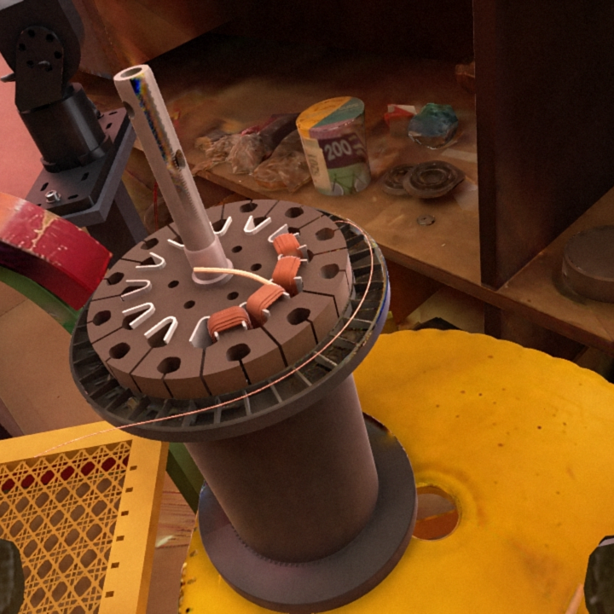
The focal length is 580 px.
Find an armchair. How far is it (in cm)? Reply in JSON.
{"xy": [9, 454], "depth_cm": 46.8}
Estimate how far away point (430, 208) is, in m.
0.686
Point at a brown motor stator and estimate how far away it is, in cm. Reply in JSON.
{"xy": [238, 298], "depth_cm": 25.8}
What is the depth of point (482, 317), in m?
1.026
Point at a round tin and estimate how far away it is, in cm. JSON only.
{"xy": [606, 256], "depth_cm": 51.8}
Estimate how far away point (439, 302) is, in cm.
108.2
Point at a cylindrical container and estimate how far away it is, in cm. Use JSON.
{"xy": [346, 173], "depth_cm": 73.0}
